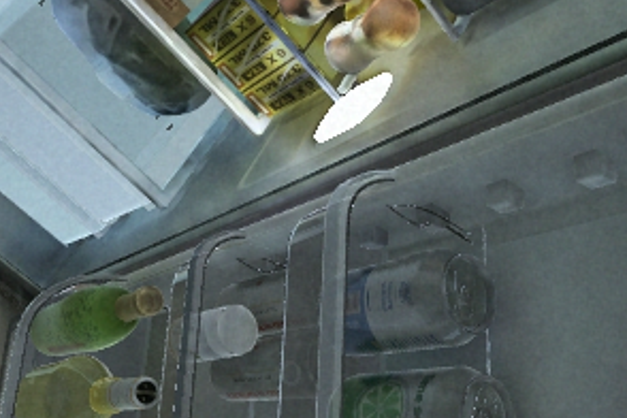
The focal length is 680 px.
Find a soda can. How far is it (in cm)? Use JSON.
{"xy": [442, 291], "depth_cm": 42.6}
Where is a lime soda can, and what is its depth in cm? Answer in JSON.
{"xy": [391, 404], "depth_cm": 44.9}
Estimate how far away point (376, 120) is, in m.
0.67
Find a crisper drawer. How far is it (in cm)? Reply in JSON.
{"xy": [11, 103], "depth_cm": 103.4}
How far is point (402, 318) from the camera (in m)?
0.45
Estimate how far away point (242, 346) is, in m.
0.58
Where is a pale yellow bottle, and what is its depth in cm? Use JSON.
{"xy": [75, 395], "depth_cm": 67.1}
